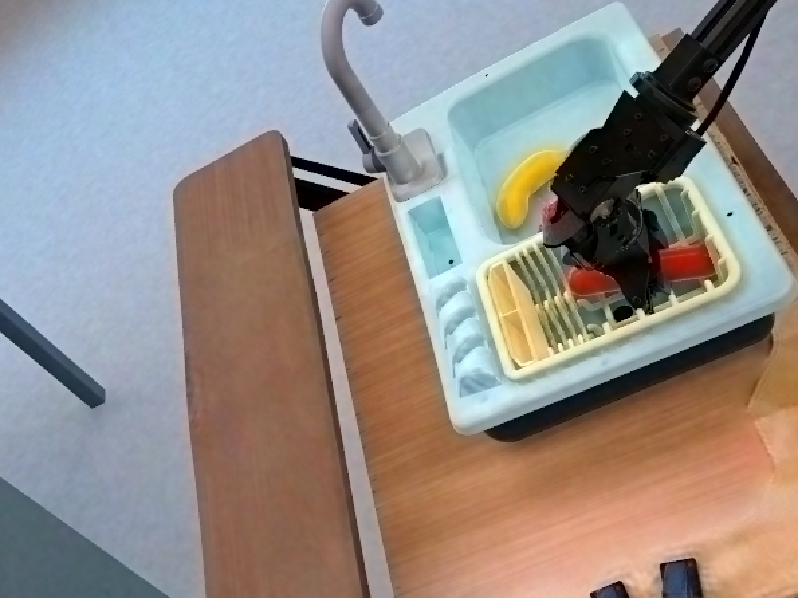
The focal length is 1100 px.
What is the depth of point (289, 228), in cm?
106.6
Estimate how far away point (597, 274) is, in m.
0.870
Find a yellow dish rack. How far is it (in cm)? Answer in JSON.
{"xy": [525, 346], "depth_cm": 87.5}
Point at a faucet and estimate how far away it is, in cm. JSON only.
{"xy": [427, 161], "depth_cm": 101.9}
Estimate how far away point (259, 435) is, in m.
0.932
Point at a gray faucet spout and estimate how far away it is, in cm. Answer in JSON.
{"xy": [394, 156], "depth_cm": 99.2}
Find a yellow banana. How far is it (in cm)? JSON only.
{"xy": [513, 212], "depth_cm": 98.6}
